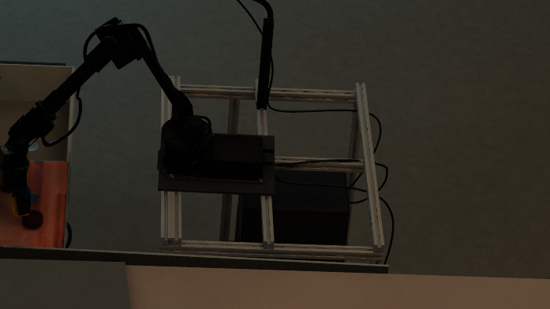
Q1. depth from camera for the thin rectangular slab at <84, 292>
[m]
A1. 4.06

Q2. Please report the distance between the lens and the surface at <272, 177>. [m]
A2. 4.55

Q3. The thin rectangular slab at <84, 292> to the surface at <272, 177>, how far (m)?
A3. 0.62

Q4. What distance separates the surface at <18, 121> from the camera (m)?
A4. 4.36

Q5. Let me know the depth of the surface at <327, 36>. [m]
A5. 6.08

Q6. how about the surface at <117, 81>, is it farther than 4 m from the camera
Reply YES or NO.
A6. YES

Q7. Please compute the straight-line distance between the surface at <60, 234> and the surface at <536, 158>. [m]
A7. 1.63

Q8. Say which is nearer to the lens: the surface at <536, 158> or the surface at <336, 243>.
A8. surface at <336, 243>

